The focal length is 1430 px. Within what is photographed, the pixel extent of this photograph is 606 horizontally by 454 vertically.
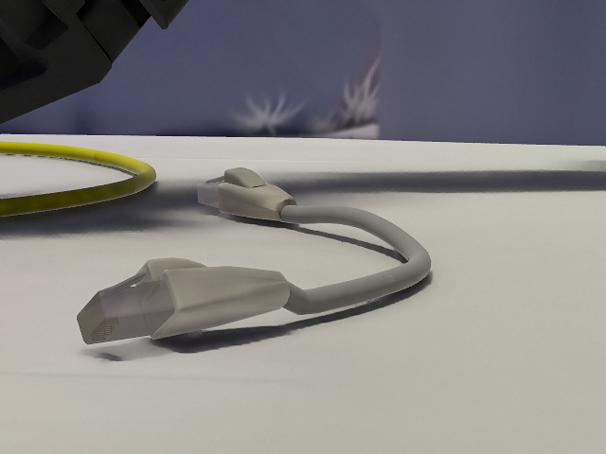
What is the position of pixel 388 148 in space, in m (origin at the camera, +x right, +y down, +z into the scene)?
(0.043, -0.040, 0.714)

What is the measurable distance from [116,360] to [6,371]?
0.021 m

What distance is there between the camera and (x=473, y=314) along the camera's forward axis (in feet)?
1.036

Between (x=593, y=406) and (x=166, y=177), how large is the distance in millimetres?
353

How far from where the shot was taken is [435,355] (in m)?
0.277

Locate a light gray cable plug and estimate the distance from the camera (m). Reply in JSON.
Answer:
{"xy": [189, 291], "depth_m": 0.277}

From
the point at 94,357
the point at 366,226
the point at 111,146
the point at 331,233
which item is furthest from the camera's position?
the point at 111,146

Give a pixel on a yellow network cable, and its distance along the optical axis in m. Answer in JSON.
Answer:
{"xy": [103, 158], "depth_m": 0.610}

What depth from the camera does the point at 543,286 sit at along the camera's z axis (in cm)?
35.0

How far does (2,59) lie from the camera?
0.462 meters

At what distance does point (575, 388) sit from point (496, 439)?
0.120 feet

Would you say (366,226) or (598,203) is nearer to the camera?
(366,226)

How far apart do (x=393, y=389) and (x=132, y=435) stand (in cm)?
5.2

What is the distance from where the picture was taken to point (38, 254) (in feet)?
1.272

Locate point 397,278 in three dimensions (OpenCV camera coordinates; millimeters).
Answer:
(22, 12, 329)

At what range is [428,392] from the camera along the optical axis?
0.250m

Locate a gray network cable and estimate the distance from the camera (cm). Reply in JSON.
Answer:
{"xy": [317, 214], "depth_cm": 42.5}

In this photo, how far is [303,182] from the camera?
564 millimetres

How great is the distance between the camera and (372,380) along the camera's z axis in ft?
0.845

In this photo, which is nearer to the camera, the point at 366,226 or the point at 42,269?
the point at 42,269
